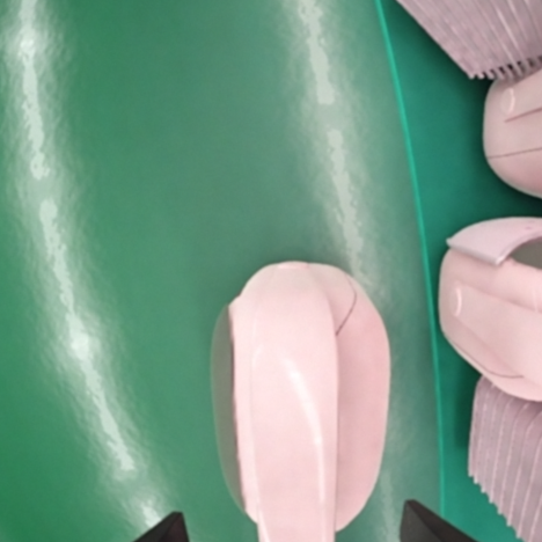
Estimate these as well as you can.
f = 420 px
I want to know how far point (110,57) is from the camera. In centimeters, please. 20.1 cm
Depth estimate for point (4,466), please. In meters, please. 0.248 m
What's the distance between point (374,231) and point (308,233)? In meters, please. 0.034 m
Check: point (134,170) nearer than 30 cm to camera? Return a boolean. true
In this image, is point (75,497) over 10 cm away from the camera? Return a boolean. true
